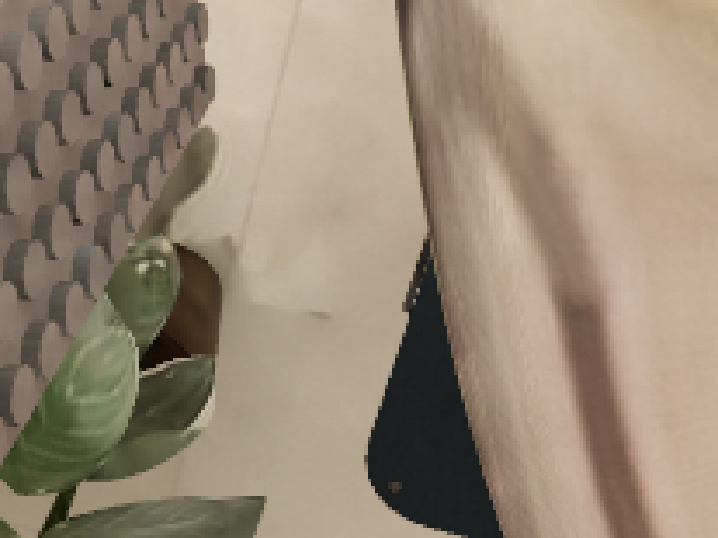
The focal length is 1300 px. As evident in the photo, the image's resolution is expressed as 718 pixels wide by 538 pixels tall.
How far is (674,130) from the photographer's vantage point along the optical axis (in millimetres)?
91

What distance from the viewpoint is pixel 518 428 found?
0.11 m

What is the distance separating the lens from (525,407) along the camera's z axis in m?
0.11

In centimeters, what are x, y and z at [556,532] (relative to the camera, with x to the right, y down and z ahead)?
(1.7, 2.3, 11.4)

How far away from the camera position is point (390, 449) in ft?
3.78

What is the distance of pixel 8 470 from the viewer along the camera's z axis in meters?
1.07

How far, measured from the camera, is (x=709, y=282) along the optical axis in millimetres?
97

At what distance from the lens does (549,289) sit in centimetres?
9.9

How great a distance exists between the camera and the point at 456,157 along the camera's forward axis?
3.75 inches

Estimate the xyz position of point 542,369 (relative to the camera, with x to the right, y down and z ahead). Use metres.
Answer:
(0.015, 0.008, 0.104)

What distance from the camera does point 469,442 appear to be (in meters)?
1.14
